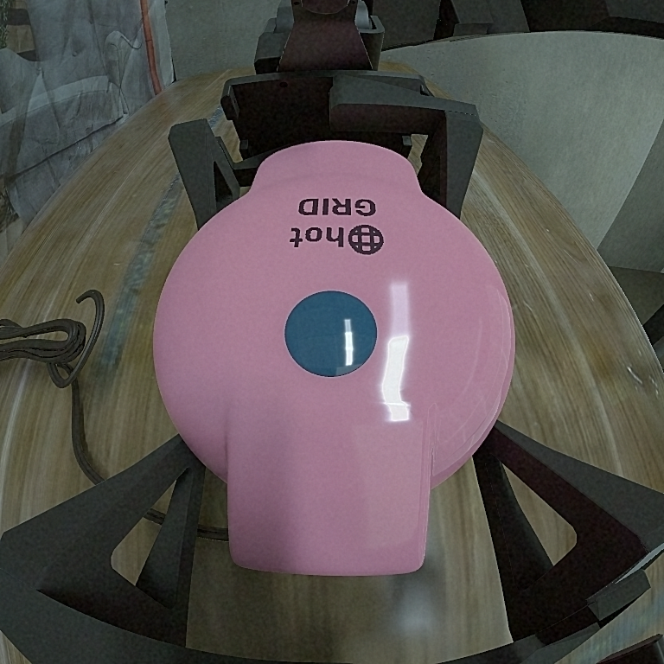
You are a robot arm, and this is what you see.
Which one's nearer, the spot at (x=168, y=379) or the spot at (x=542, y=233)?
=> The spot at (x=168, y=379).
Which one's nearer, the pink mini sandwich press located at (x=354, y=322) or the spot at (x=199, y=97)?
=> The pink mini sandwich press located at (x=354, y=322).
Which one's nearer, the spot at (x=422, y=358) or the spot at (x=103, y=289)?
=> The spot at (x=422, y=358).
Which one's nearer, the spot at (x=583, y=114) or the spot at (x=277, y=618)?
=> The spot at (x=277, y=618).
Using depth, how far is the spot at (x=103, y=289) from the spot at (x=583, y=114) (inches)?
=> 62.5 in.
